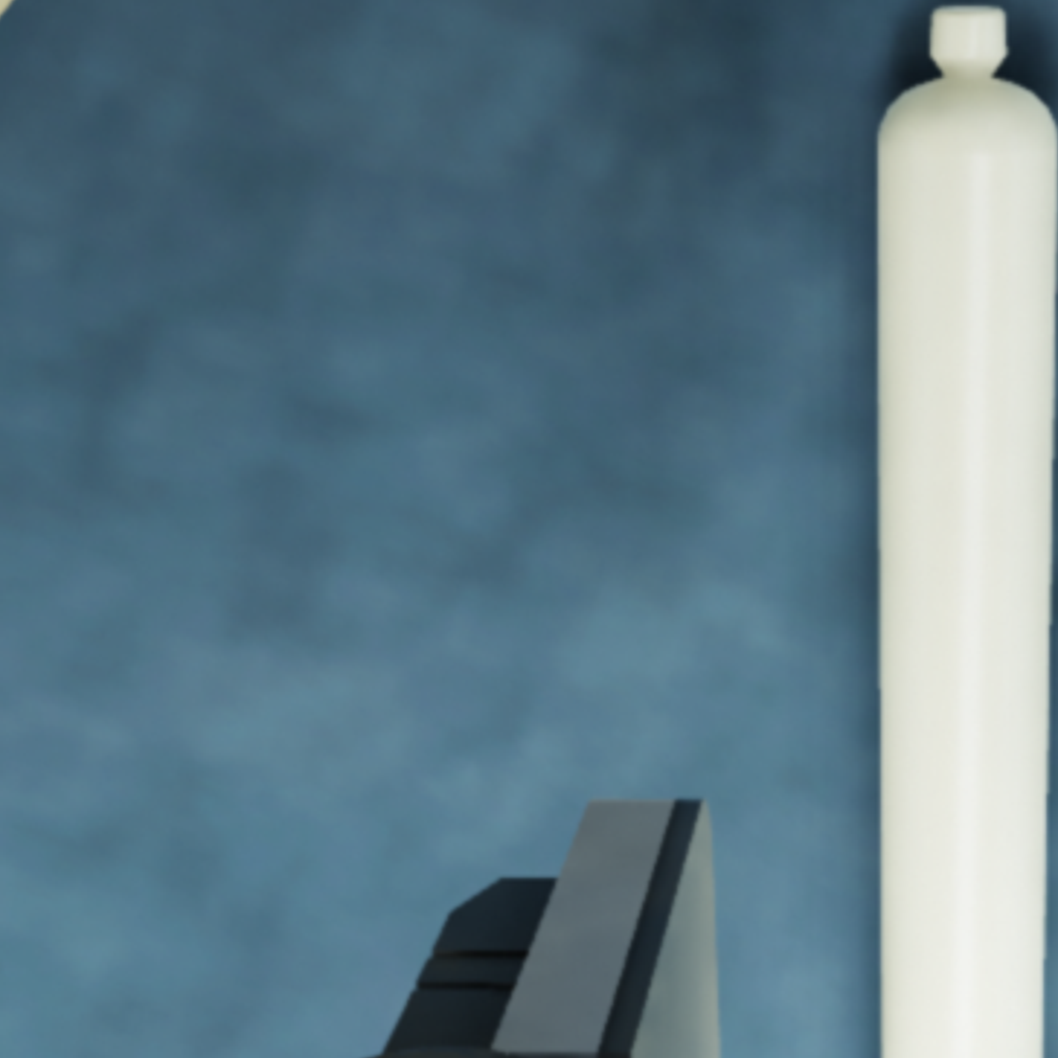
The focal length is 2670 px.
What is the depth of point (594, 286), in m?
0.194
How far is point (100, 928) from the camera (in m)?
0.212
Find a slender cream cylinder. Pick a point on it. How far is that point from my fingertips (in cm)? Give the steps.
Where the fingertips would meet: at (971, 990), depth ≈ 15.5 cm
Slender cream cylinder: at (983, 260), depth ≈ 18.0 cm
Forward = object depth - fingertip depth = 18.0 - 15.5 = 2.5 cm
Right of the fingertips ≈ 0.2 cm
Down from the fingertips ≈ -4.7 cm
Total distance = √(forward² + right² + down²) = √(2.5² + 0.2² + (-4.7)²) = 5.3 cm
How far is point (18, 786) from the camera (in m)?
0.208
